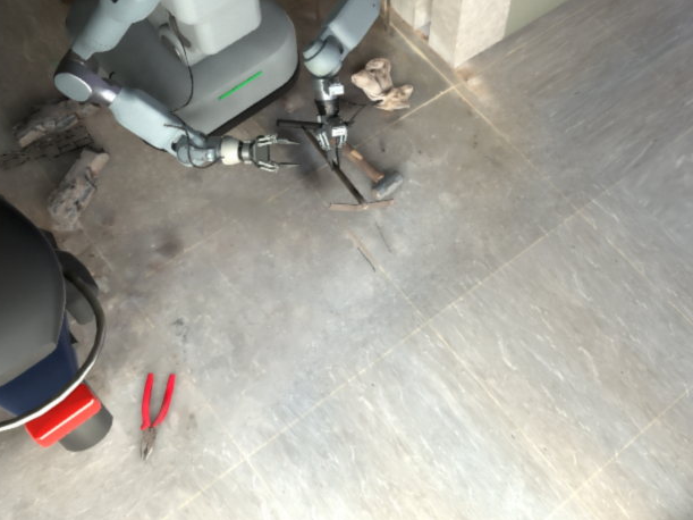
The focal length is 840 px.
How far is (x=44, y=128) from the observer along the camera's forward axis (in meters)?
2.746

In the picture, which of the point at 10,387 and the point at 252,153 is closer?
the point at 10,387

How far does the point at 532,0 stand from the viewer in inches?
112.61

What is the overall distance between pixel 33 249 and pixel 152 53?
1147mm

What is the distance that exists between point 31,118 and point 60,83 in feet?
1.764

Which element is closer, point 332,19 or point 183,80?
point 332,19

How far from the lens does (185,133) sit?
2388mm

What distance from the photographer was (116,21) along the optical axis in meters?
2.107

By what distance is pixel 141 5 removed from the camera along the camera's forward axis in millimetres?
2048

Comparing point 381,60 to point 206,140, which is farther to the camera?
point 381,60

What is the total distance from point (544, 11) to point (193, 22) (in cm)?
139.7

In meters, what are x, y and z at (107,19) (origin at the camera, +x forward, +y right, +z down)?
(2.111, -0.579, -0.585)

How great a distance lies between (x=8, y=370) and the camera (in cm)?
154.3

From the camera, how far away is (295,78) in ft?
9.078

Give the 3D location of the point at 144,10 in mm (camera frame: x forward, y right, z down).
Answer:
(2075, -482, -600)

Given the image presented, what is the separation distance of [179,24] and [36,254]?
0.985 meters

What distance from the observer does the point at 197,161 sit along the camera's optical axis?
2415mm

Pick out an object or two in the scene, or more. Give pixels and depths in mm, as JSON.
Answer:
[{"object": "hammer", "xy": [378, 191], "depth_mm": 2596}, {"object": "crumpled beige cloth rag", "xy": [397, 97], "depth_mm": 2793}, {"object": "red handled pliers", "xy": [145, 403], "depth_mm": 2329}, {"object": "rough elongated block", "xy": [77, 198], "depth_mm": 2601}]
